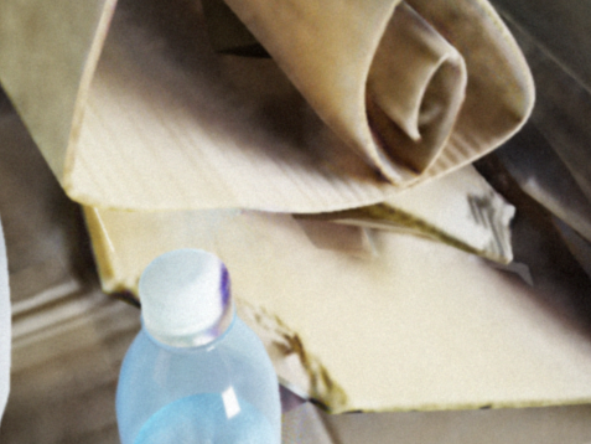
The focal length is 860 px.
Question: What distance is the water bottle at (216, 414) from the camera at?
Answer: Looks like 0.308 m.

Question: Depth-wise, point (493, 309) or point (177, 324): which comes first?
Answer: Closer: point (177, 324)

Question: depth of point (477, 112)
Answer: Maybe 0.379 m.

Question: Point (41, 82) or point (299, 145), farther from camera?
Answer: I think point (299, 145).

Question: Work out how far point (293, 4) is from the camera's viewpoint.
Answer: 0.311 m, roughly.

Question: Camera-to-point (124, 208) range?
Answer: The depth is 0.269 m.

